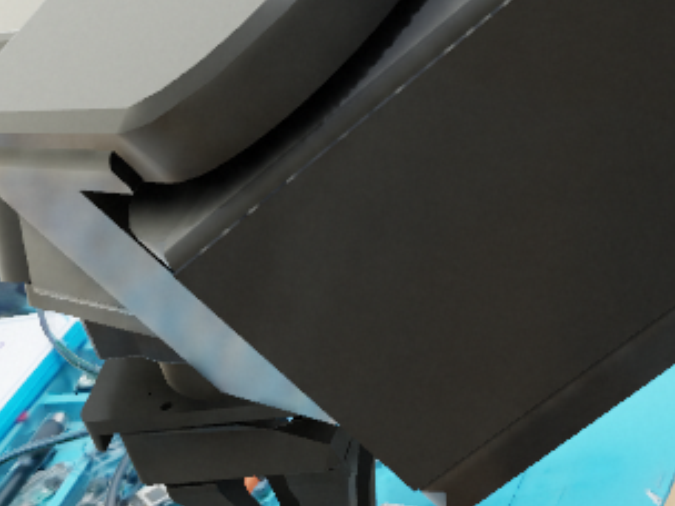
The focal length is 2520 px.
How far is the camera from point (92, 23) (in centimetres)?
51.0

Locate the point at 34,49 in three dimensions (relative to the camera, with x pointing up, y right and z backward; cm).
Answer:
(4.3, -6.4, -53.5)

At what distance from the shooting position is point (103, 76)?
1.541ft

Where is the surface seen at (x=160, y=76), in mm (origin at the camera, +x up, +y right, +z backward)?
(31, -31, -437)

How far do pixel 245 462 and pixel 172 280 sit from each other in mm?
291

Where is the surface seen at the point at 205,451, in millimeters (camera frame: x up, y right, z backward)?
(-63, -42, -797)

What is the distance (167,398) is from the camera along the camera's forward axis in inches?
31.36

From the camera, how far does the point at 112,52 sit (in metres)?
0.48

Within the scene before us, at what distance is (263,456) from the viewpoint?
792 mm

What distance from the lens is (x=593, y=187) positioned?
0.42 meters

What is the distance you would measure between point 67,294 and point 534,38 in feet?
0.87

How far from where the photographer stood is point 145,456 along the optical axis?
2.628ft

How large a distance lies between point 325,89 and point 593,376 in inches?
2.73

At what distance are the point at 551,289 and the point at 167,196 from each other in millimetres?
76

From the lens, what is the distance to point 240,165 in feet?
1.44

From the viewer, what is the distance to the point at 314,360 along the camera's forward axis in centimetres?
44.1
